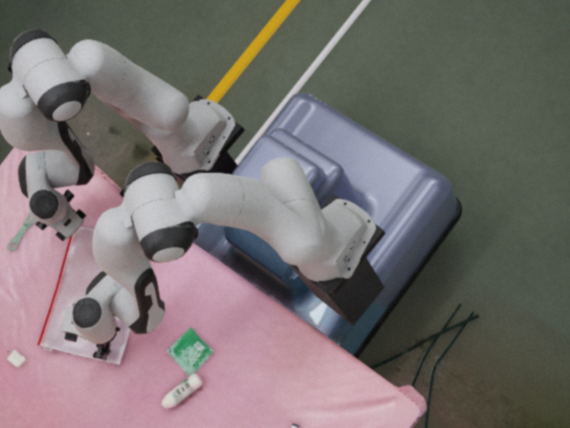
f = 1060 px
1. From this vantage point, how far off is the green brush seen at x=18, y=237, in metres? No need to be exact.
2.9 m.
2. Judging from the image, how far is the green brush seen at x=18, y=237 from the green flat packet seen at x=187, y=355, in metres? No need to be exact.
0.6 m.
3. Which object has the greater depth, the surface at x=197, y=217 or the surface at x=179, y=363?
The surface at x=179, y=363.
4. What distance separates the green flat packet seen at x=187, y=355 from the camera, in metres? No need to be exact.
2.7 m.
